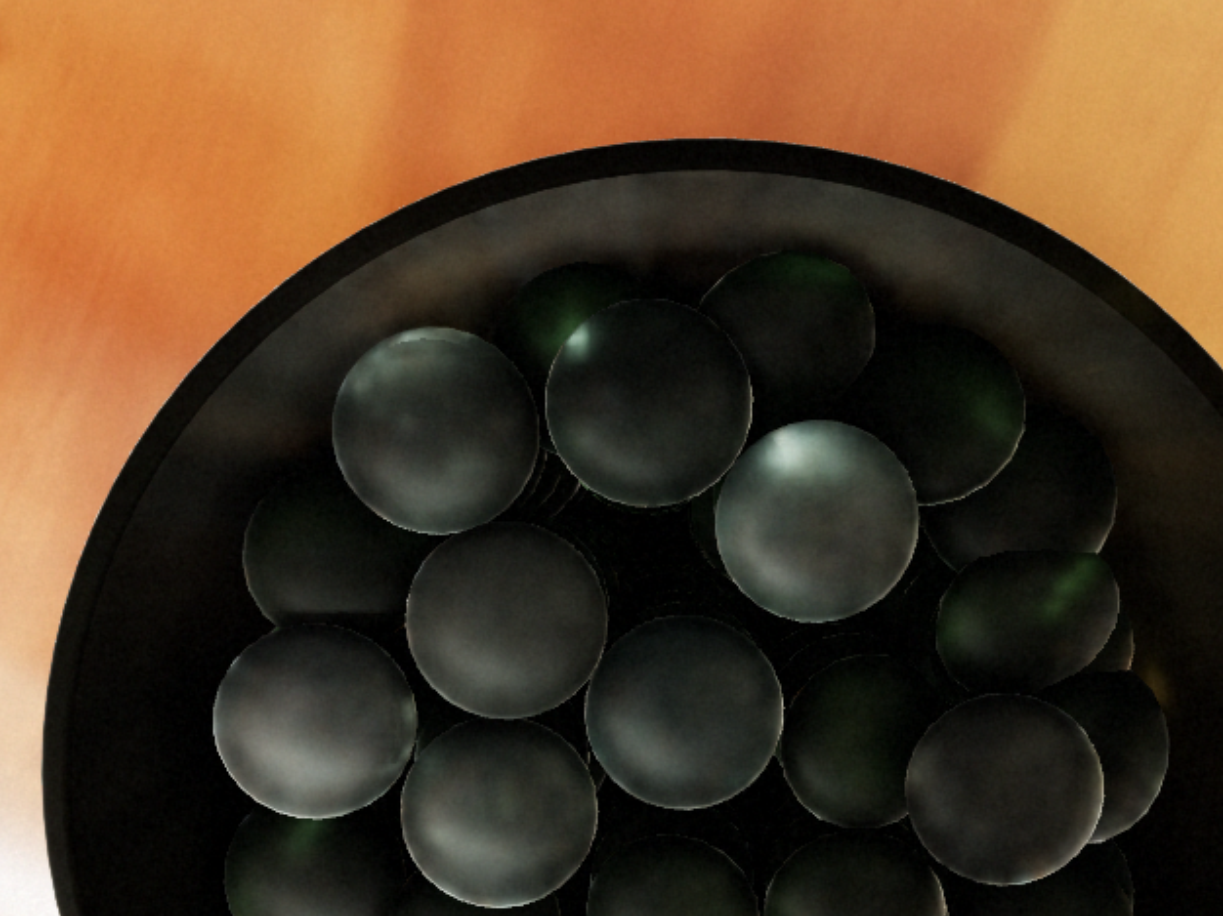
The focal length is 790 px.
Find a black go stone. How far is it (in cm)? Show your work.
Pixel: (473, 625)
Endpoints: (406, 620), (607, 620)
Size in pixels = 607 - 406 = 201 px
Real size ≈ 2.0 cm
Depth = focal length · real size / size in pixels = 790 · 2.0 / 201 = 7.9 cm
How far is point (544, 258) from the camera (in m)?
0.084
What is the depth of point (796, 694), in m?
0.096
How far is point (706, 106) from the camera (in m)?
0.126
